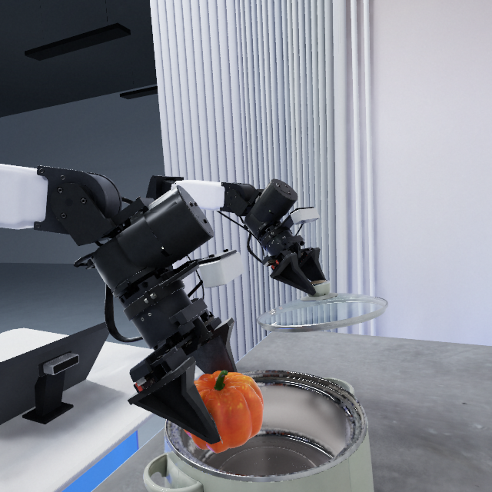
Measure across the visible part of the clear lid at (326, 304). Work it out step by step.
Actual size ~ 21.3 cm
Edges: (262, 313), (377, 297)
Apparent size = sqrt((377 - 262)**2 + (313 - 297)**2) = 116 px
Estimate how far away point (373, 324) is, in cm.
175.2
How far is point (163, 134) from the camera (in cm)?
207.0
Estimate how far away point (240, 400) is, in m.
0.355
